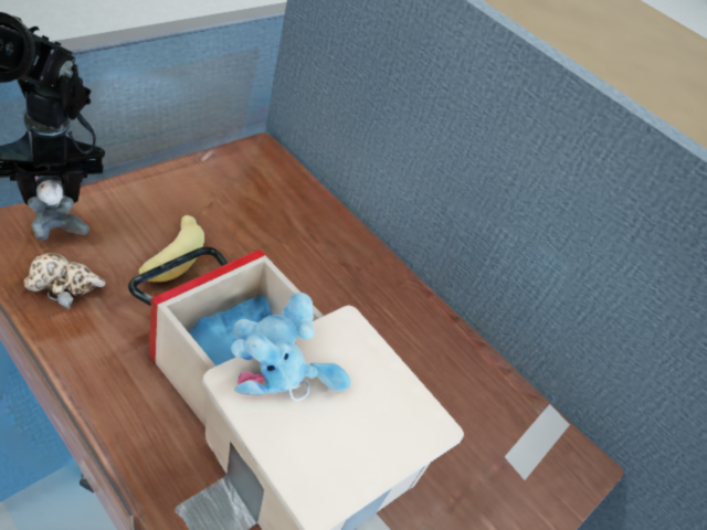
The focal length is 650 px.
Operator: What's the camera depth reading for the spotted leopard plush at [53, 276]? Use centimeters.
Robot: The camera is 61.6 cm from the spotted leopard plush at [53, 276].
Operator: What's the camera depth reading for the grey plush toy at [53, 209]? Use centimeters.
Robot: The camera is 65.6 cm from the grey plush toy at [53, 209].
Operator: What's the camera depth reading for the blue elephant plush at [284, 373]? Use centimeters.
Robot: The camera is 47.6 cm from the blue elephant plush at [284, 373].
